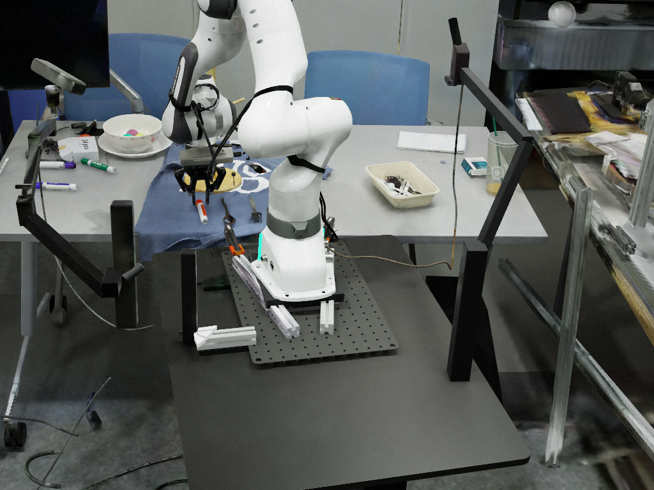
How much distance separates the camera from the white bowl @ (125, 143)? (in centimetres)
About 282 centimetres from the camera.
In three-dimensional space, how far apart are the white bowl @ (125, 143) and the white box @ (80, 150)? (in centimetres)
Roughly 13 centimetres.
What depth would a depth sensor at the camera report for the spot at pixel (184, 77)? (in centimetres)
219 centimetres or so.
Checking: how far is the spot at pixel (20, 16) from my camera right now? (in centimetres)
274 centimetres.
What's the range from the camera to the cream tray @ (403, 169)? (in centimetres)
Close to 281 centimetres.
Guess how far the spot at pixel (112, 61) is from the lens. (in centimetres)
The depth is 346 centimetres.
